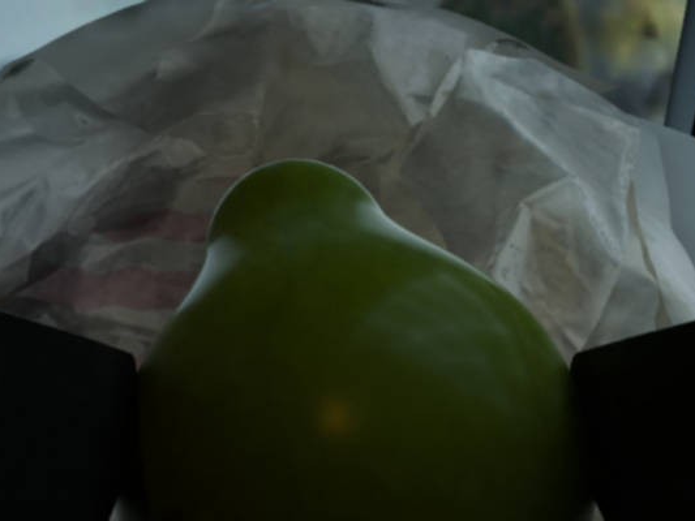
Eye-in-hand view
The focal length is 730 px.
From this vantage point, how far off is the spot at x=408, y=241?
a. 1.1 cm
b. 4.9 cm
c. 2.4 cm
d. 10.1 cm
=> d
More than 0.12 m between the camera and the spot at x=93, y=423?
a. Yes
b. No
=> b
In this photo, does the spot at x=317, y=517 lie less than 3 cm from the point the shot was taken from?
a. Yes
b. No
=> b
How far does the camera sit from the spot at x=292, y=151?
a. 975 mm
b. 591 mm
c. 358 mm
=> c
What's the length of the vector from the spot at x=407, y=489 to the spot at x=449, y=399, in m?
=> 0.011 m
